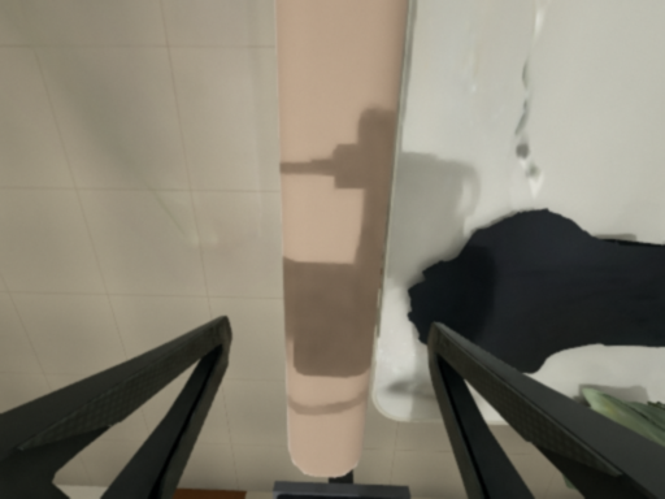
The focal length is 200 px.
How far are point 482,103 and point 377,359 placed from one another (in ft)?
1.217

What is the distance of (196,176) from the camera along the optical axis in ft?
3.331

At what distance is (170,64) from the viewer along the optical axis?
2.941 feet

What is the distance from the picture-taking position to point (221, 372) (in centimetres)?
8.6

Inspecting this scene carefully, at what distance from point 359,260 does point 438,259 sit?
222 mm

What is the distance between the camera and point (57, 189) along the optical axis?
104.6cm

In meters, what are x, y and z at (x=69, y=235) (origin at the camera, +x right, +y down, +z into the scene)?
(-1.436, -0.074, 1.109)

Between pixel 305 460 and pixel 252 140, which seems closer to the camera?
pixel 305 460

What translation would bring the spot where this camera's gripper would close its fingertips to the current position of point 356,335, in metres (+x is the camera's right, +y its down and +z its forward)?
(0.017, 0.012, 0.024)

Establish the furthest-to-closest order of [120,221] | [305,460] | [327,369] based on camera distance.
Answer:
[120,221], [305,460], [327,369]

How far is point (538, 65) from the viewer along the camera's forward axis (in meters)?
0.224

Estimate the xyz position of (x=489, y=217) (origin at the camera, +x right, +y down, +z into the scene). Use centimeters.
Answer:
(20.6, -4.2, 26.7)

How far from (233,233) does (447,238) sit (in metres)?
1.066

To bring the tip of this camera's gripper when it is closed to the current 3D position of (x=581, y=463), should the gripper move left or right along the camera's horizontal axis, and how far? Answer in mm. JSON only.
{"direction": "right", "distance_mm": 48}

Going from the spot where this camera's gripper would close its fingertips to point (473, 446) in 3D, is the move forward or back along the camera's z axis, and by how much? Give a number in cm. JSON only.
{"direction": "back", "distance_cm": 2.8}

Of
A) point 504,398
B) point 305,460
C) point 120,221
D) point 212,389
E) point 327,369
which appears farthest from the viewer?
point 120,221

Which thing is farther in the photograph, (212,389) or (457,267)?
(457,267)

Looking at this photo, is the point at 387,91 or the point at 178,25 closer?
the point at 387,91

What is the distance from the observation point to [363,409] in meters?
0.139

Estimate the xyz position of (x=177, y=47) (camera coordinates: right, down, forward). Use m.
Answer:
(-0.673, -0.875, 0.880)

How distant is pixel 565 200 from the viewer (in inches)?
10.24

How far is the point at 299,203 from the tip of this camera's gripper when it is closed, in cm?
6.2

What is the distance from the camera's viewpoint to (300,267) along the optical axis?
0.108m

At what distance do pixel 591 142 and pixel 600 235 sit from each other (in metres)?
0.123

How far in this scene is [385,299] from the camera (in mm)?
301

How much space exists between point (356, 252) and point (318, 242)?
0.79 inches

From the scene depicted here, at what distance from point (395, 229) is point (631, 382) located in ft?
1.551
